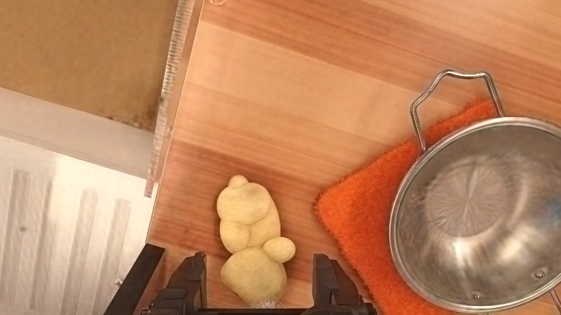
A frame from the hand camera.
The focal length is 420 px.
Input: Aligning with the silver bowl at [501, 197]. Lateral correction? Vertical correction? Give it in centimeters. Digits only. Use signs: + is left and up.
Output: (-12.5, 3.4)
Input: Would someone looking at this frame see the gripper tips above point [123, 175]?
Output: no
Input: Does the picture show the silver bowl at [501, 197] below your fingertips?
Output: no
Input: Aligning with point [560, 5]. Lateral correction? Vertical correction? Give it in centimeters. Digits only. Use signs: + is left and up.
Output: (-13.9, 12.6)
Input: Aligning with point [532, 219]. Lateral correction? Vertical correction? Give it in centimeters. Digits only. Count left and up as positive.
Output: (-13.9, 2.4)
